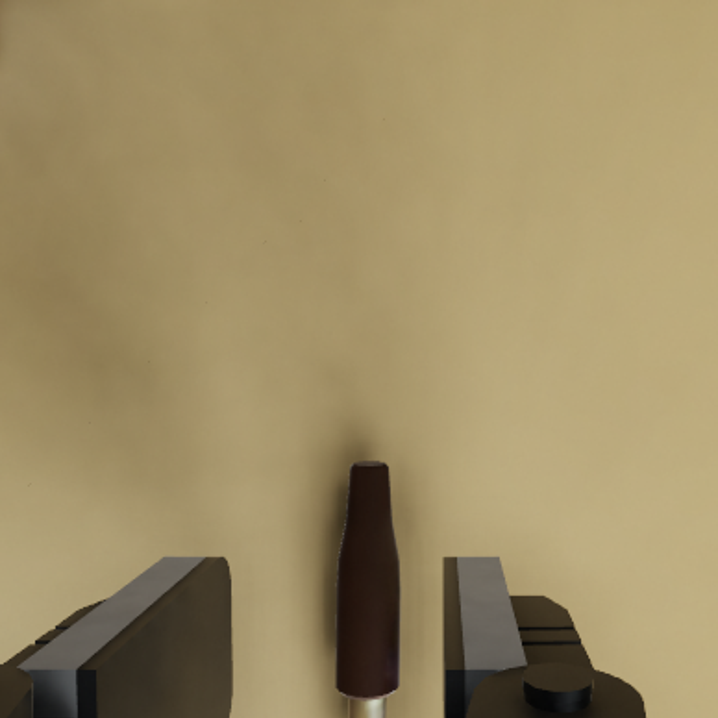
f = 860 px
How far apart sideways are the gripper tips and the surface at (58, 49), and in what direction?
A) right 4 cm
B) left 4 cm
=> B)
How far must the jaws travel forward to reach the level of the barrel plug?
A) 3 cm
B) 2 cm
C) 4 cm
=> B)
How far back from the lens is the surface at (58, 49)?
A) 24 cm
B) 12 cm
=> B)
Does the hand have to go higher or lower in its camera image to point at the surface at (58, 49)?
A) up
B) down
=> A)
